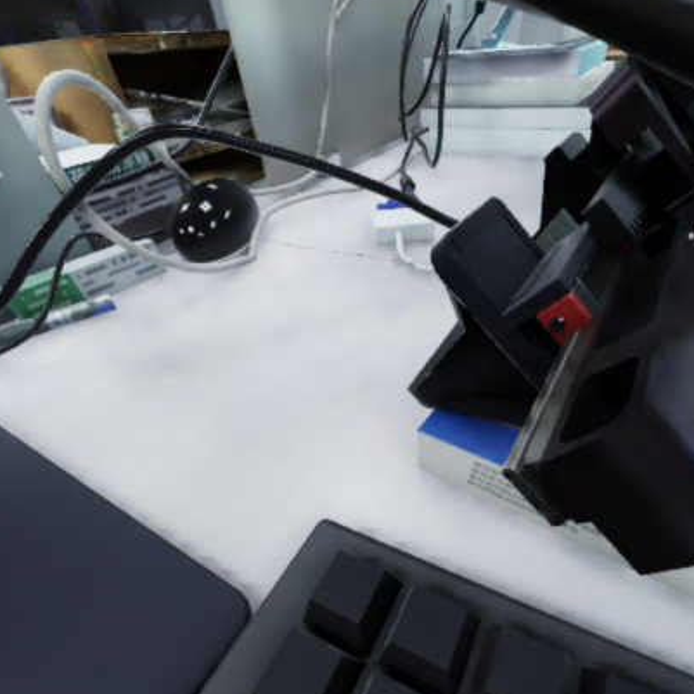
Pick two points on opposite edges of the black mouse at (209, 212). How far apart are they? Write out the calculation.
True size ≈ 6.4 cm
Edge pixels: (195, 184), (231, 255)
Size in pixels = √((231 - 195)² + (255 - 184)²) = 80 px
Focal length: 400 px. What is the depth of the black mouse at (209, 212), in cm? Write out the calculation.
Distance = focal length × true size / size in pixels = 400 × 6.4 / 80 = 32.0 cm
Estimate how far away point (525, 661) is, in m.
0.079
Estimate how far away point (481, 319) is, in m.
0.075
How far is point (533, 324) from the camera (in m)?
0.073
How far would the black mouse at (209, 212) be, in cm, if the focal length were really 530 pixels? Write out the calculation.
Distance = focal length × true size / size in pixels = 530 × 6.4 / 80 = 42.4 cm
